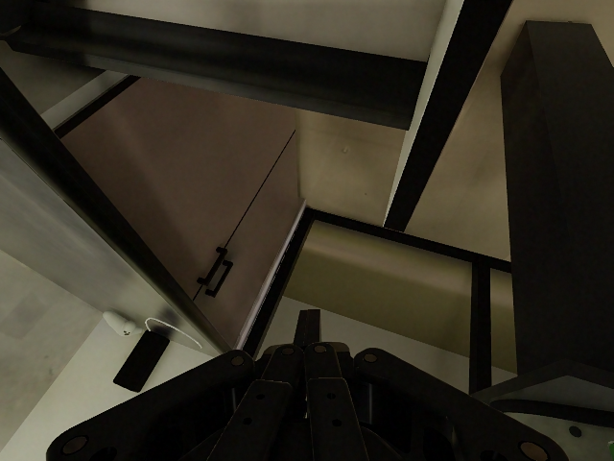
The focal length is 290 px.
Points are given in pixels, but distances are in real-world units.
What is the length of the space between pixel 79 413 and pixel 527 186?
1.382 meters

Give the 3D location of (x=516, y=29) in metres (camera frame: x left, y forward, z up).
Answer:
(-0.516, 0.724, 0.495)

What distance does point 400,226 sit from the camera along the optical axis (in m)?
0.247

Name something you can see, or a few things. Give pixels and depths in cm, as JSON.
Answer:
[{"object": "small white rounded gadget", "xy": [125, 325], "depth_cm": 100.4}, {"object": "black rectangular slab", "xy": [148, 357], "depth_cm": 101.2}]

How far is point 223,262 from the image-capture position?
800mm

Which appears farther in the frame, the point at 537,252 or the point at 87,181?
the point at 537,252

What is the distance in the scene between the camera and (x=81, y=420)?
955mm

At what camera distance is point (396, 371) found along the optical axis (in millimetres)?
96

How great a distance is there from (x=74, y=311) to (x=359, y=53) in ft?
4.004

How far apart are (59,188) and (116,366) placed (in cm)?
99.4

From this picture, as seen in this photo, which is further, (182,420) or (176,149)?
(176,149)

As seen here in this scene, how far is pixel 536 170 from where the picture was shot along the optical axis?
454mm

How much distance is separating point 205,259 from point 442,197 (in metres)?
0.965

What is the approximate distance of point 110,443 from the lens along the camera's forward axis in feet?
0.242

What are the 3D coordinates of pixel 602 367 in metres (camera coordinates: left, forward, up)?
(-0.257, 0.256, -0.119)

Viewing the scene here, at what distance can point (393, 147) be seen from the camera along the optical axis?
1099 millimetres

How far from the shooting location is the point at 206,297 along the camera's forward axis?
0.769 meters

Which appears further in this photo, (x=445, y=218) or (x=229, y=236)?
(x=445, y=218)
